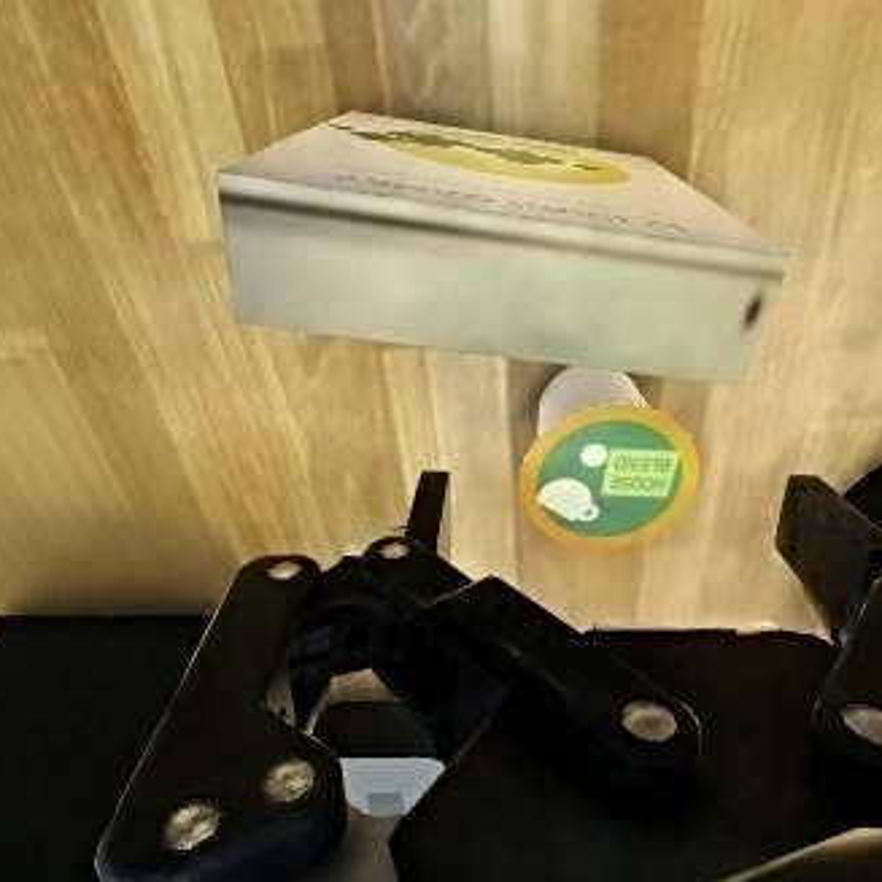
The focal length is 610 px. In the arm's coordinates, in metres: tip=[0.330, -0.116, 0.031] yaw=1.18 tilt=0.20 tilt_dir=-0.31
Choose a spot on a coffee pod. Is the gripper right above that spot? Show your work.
Coffee pod: at (613, 486)
Spot straight below the gripper: (605, 475)
Gap right in the image: about 0.003 m
Gap up in the image: about -0.004 m
Image right, in the arm's axes = (cos(yaw), sin(yaw)) = (cos(1.18), sin(1.18)) = (0.381, 0.925)
Image up, in the arm's axes = (-sin(yaw), cos(yaw)) = (-0.925, 0.381)
Move = gap right * image right + gap up * image up = 0.003 * (0.381, 0.925) + (-0.004) * (-0.925, 0.381) = (0.005, 0.001) m
Target = tip + move = (0.330, -0.116) + (0.005, 0.001) = (0.335, -0.115) m
Length of the move = sqrt(0.005^2 + 0.001^2) = 0.005 m
Lined up (within 0.02 m)? 0.005 < 0.02, so yes
